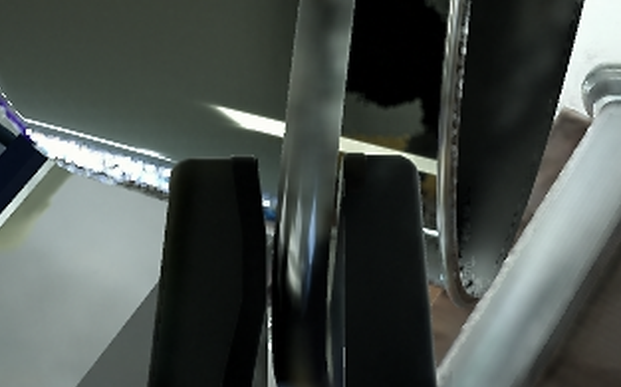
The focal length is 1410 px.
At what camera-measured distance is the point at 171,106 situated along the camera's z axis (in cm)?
14.4

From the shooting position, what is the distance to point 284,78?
5.28 inches

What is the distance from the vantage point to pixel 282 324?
0.114 metres

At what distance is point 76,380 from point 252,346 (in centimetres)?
198.6

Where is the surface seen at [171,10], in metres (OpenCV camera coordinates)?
(-0.013, -0.017, 0.134)

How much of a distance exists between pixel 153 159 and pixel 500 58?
0.287 ft

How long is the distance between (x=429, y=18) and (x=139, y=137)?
0.137ft

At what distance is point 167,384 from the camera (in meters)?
0.102

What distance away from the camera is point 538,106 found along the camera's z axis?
8.73 inches

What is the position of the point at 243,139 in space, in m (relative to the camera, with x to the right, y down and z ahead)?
(-0.007, -0.005, 0.144)

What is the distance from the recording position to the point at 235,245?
0.112 meters

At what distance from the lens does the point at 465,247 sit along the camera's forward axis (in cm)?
19.4

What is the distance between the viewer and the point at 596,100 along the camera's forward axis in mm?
458

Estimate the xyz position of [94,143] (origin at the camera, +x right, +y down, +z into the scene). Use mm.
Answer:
(-24, -6, 158)

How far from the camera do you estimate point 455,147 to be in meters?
0.131

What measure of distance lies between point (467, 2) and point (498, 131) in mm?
99

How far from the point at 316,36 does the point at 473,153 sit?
4.14 inches
